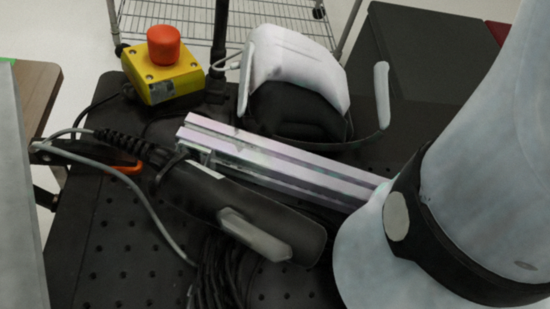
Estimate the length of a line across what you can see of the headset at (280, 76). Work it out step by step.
Actual size ≈ 17.0 cm
Edge pixels: (251, 29), (327, 151)
Size in pixels = √((327 − 251)² + (151 − 29)²) = 144 px
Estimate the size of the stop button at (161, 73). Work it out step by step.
Actual size ≈ 9.8 cm
Edge pixels: (125, 96), (192, 54)
Size in pixels = √((192 − 125)² + (96 − 54)²) = 79 px
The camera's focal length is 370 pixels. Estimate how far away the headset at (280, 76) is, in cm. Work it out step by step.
Distance from the camera = focal length × actual size ÷ size in pixels = 370 × 17.0 ÷ 144 = 43.7 cm
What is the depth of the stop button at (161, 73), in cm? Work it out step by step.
Distance from the camera = focal length × actual size ÷ size in pixels = 370 × 9.8 ÷ 79 = 45.9 cm
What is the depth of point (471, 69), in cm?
121.1
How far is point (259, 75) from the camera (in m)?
0.434
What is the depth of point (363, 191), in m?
0.413
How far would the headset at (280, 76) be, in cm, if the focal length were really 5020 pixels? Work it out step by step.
Distance from the camera = focal length × actual size ÷ size in pixels = 5020 × 17.0 ÷ 144 = 592.6 cm
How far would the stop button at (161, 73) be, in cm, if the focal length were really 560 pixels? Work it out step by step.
Distance from the camera = focal length × actual size ÷ size in pixels = 560 × 9.8 ÷ 79 = 69.5 cm
